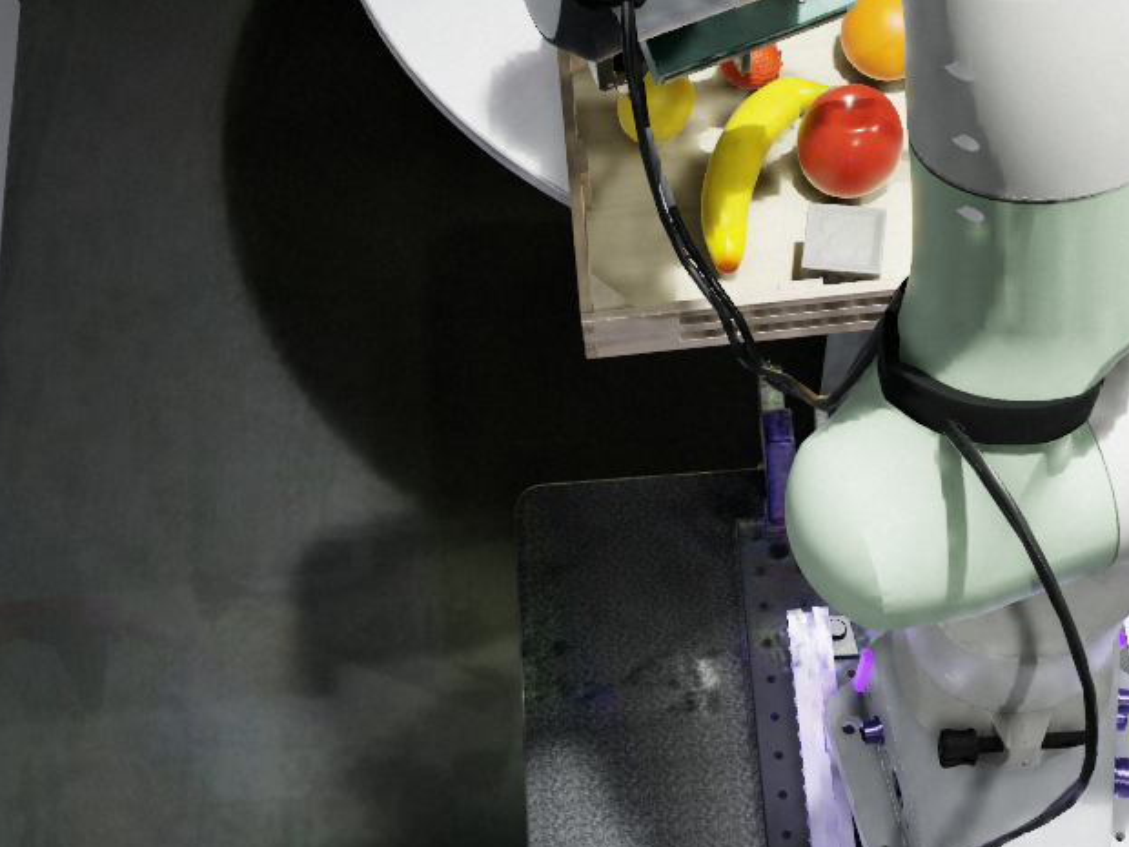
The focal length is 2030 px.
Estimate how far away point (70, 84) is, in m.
2.588
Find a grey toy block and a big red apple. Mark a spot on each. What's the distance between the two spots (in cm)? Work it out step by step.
Grey toy block: pixel (844, 235), depth ≈ 140.2 cm
Big red apple: pixel (831, 155), depth ≈ 142.8 cm
Difference in the image plane ≈ 5.9 cm
Depth difference = 142.8 − 140.2 = 2.6 cm
Distance = √(difference in the image plane² + depth difference²) = √(5.9² + 2.6²) = 6.4 cm
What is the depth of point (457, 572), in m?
2.196
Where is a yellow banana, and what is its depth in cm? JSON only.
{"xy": [729, 153], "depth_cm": 146.4}
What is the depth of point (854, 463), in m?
0.883
